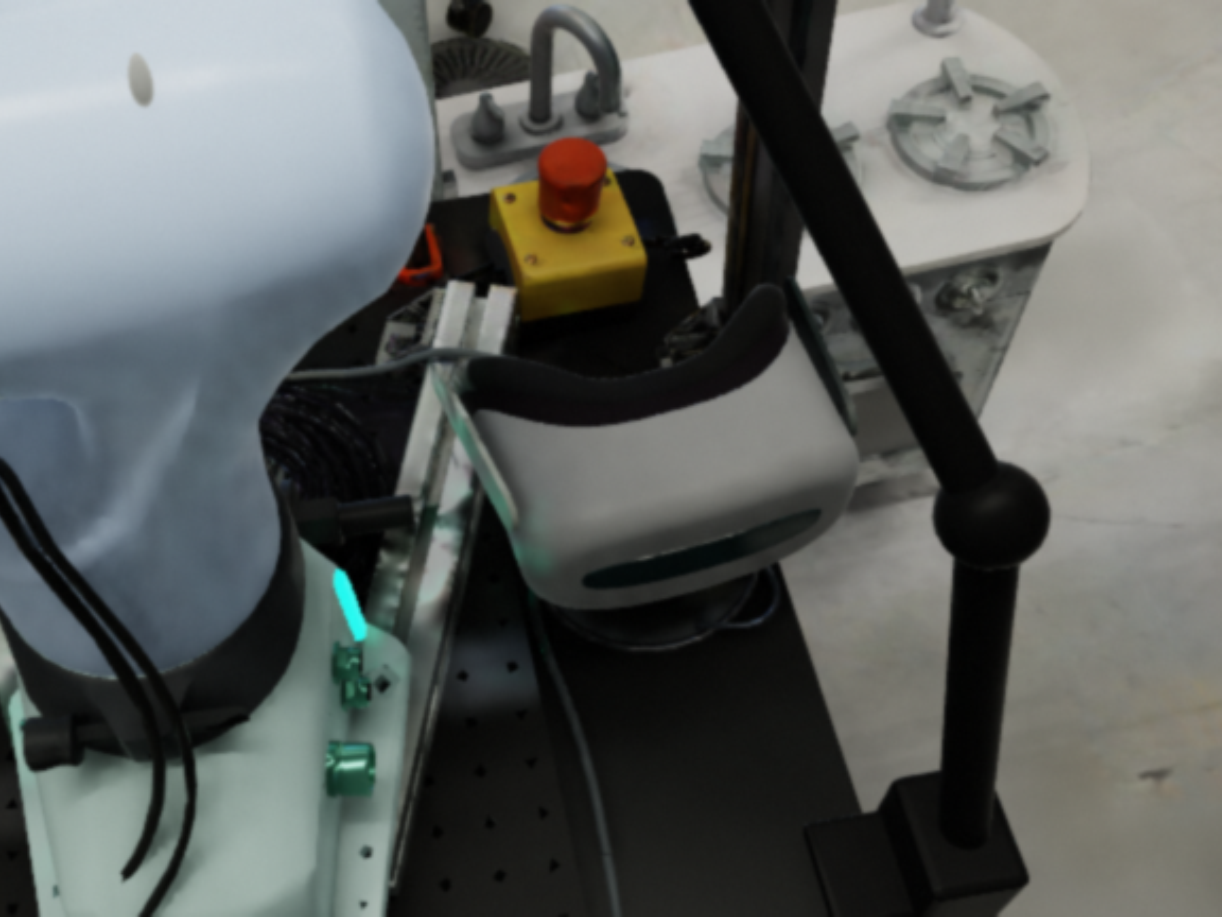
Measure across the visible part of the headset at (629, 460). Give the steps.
Real size ≈ 17.4 cm
Edges: (488, 495), (854, 406)
Size in pixels = √((854 − 488)² + (495 − 406)²) = 377 px
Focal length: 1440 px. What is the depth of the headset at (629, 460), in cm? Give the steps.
Depth = focal length × real size / size in pixels = 1440 × 17.4 / 377 = 66.5 cm
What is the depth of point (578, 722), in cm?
71.1
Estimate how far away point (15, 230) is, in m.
0.343
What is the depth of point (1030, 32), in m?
1.931
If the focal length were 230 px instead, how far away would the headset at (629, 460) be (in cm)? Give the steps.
Depth = focal length × real size / size in pixels = 230 × 17.4 / 377 = 10.6 cm
